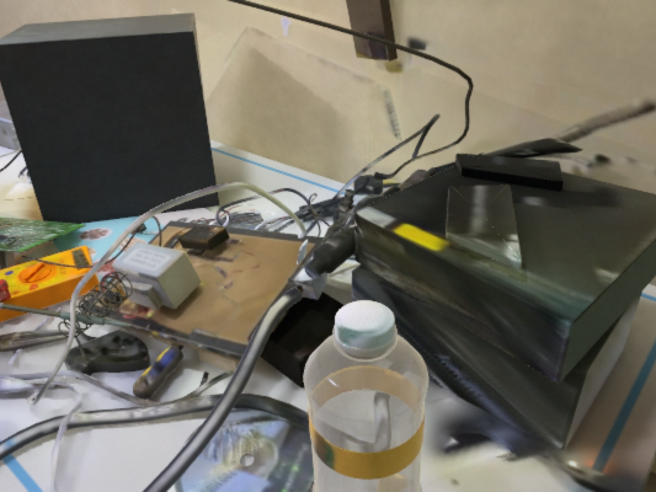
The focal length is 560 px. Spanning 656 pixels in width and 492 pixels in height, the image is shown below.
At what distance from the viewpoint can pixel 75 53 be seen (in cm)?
73.0

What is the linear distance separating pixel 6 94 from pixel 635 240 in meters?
0.75

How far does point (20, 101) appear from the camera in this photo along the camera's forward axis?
74.3 centimetres

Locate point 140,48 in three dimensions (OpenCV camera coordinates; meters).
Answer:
(-0.248, -0.261, 0.744)

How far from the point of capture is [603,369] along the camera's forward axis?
507 mm

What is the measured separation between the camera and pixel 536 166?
596mm

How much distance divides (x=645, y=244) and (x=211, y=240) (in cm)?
43.2

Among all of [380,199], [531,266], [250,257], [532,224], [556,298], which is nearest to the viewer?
[556,298]

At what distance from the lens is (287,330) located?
0.56 meters

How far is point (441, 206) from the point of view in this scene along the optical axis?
1.794 ft

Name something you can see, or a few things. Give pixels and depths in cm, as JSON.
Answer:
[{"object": "soldering iron stand", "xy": [86, 356], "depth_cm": 57.8}, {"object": "dark grey box", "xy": [147, 123], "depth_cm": 79.4}, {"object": "black box", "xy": [457, 228], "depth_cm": 48.2}, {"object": "clear plastic water bottle", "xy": [361, 438], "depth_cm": 32.0}]

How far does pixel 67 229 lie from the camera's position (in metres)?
0.79

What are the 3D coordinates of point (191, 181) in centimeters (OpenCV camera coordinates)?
(-20.7, -9.8, 85.1)

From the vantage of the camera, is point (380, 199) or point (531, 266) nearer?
point (531, 266)

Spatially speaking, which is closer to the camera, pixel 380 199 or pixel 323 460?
pixel 323 460

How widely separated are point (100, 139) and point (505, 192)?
561mm

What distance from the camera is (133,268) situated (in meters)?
0.58

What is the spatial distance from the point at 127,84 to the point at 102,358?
0.39 meters
